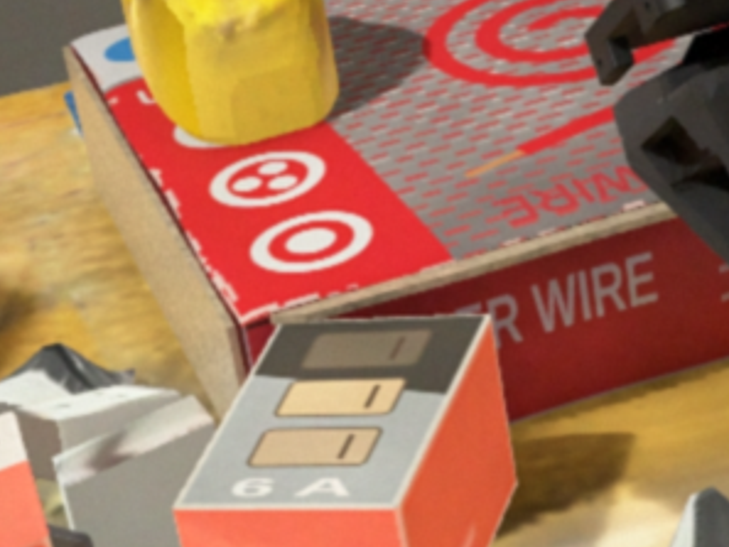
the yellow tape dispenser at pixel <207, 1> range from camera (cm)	72.4
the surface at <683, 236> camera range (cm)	67.7
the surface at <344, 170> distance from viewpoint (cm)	71.1
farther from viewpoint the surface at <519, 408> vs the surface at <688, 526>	surface at <519, 408>
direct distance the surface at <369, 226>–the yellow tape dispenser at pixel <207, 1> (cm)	9.1
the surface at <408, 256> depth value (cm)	66.2
